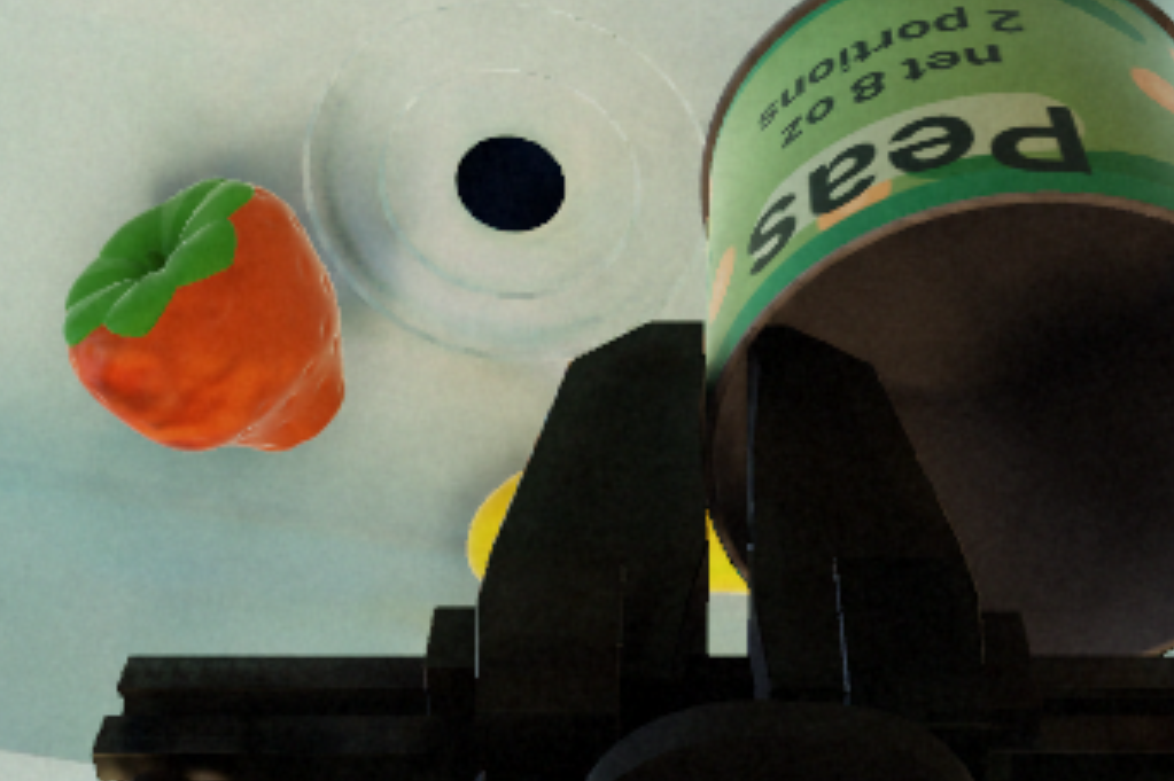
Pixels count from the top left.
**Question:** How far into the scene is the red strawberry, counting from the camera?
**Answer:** 243 millimeters

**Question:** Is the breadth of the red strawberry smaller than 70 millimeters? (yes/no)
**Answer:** Yes

